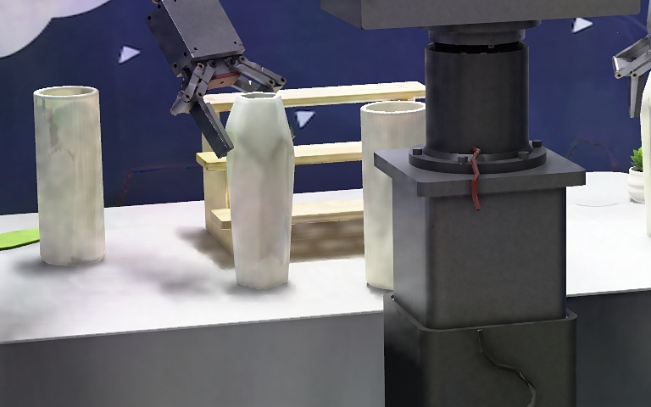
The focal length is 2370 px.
Q: Quick one: is the white faceted vase @ (x=261, y=122) under 0.4 ft wide?
A: yep
Q: How long is the white cylindrical vase @ (x=72, y=173), as best you can tell? Give it in feet.
A: About 0.7 ft.
Q: Guess the length of the white faceted vase @ (x=261, y=122). Give it in feet.
A: It's 0.7 ft long.
Q: narrower than 0.4 ft, the white cylindrical vase @ (x=72, y=173)?
A: yep
